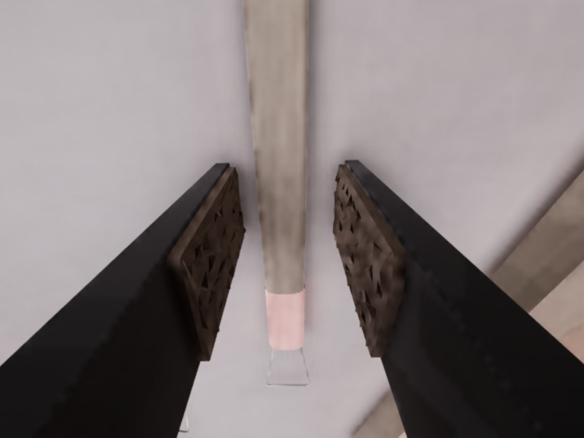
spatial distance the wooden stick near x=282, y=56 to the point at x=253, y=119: 0.6 in.
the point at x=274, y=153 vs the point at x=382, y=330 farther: The point at x=274, y=153.
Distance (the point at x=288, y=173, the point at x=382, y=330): 1.7 in.
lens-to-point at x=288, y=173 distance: 2.7 in.
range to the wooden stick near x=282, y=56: 2.2 in.
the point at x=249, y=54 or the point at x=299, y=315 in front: The point at x=249, y=54.
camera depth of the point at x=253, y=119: 2.5 in.
